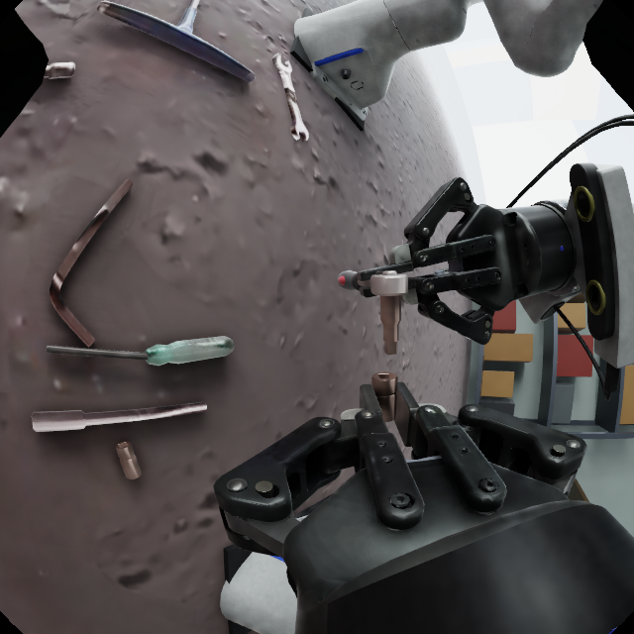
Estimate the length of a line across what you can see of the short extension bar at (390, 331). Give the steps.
Physical span ~ 3.4 cm
Opposite edges: (390, 296), (390, 354)
Span in the image = 354 - 296 = 58 px
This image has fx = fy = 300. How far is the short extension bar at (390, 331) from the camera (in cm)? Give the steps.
Depth = focal length * physical span / span in the image = 300 * 3.4 / 58 = 17.6 cm
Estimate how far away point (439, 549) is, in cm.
3.1
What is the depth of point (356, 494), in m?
0.07
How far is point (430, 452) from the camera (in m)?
0.10
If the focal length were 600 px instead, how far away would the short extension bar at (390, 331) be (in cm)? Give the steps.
Depth = focal length * physical span / span in the image = 600 * 3.4 / 58 = 35.2 cm
